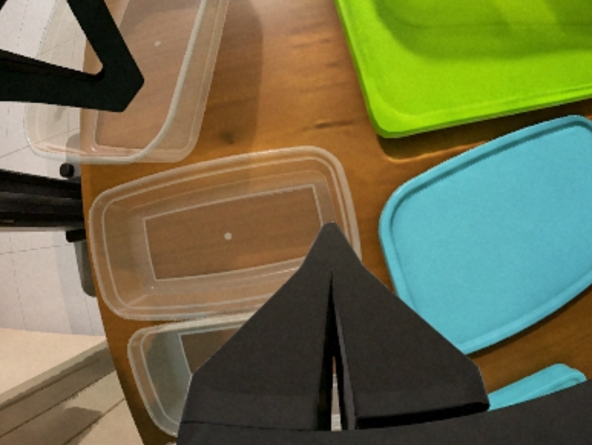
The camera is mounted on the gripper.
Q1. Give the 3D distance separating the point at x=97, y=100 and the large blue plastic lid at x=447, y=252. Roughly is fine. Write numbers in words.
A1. Nineteen centimetres

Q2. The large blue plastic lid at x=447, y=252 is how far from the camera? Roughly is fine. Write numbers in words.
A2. Eighteen centimetres

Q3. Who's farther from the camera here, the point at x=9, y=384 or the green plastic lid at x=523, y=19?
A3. The point at x=9, y=384

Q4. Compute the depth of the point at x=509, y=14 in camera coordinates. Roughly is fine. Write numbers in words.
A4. Seventeen centimetres

